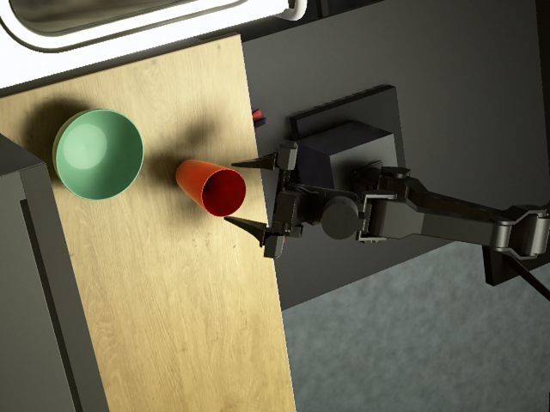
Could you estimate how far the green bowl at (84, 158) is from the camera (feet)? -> 6.6 ft
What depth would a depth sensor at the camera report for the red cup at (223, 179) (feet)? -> 6.8 ft
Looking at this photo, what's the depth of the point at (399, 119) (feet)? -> 8.1 ft
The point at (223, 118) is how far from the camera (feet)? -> 6.9 ft
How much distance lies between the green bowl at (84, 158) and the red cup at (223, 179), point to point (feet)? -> 0.8 ft
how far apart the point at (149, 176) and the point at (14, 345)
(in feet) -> 4.6 ft
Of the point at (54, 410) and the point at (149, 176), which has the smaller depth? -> The point at (54, 410)
